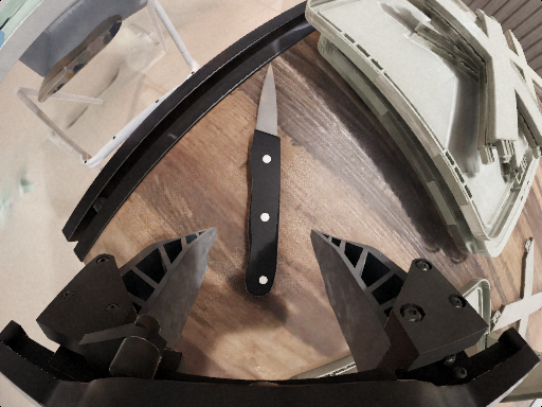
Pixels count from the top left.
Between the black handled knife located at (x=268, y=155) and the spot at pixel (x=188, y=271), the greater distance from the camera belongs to the black handled knife located at (x=268, y=155).
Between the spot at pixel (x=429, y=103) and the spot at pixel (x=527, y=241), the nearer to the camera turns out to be the spot at pixel (x=429, y=103).
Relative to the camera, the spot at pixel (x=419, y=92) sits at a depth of 0.14m.
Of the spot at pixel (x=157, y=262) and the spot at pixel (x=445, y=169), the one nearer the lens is the spot at pixel (x=157, y=262).
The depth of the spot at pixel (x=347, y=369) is 0.15m.
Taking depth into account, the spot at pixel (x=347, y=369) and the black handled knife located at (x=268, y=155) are 0.18m apart.
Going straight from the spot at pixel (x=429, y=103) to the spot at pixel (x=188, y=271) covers 0.19m.
